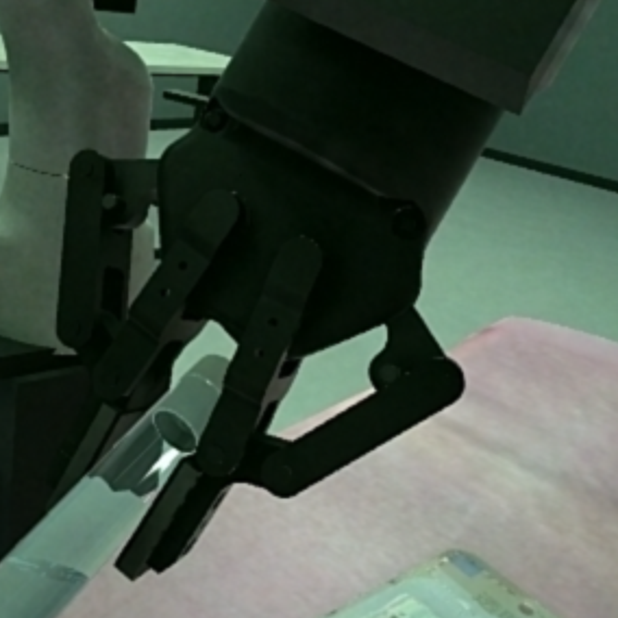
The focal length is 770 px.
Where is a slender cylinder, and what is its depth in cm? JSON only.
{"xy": [38, 564], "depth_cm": 18.9}
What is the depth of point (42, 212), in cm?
58.6
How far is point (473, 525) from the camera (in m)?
0.488
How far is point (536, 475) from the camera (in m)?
0.552
